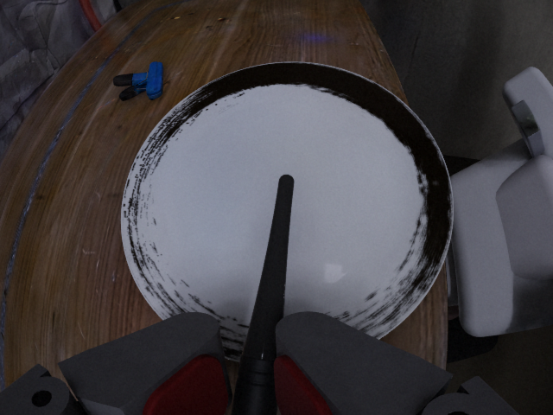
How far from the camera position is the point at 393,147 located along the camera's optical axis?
186 millimetres

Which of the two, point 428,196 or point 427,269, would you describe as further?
point 428,196

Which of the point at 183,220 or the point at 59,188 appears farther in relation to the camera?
the point at 59,188

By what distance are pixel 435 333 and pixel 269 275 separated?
0.419 ft

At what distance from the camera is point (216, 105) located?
0.735ft

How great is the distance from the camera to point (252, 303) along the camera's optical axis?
0.491ft

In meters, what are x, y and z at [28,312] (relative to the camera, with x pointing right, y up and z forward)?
(-0.274, -0.116, 0.159)

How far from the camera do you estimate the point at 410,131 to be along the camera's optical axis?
0.601ft

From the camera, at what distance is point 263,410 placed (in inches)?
2.64

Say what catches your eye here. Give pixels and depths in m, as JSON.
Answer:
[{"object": "blue clip", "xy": [155, 82], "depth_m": 0.255}]

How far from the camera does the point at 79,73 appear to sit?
35.5 cm

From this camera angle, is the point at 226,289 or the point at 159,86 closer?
the point at 226,289

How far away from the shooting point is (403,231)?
0.515ft

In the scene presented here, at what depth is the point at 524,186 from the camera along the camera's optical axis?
0.244m

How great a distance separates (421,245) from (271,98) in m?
0.182

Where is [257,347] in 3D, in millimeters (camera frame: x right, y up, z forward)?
(-7, -50, 80)

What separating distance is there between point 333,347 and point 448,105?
121.1 centimetres

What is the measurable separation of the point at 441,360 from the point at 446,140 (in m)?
1.300
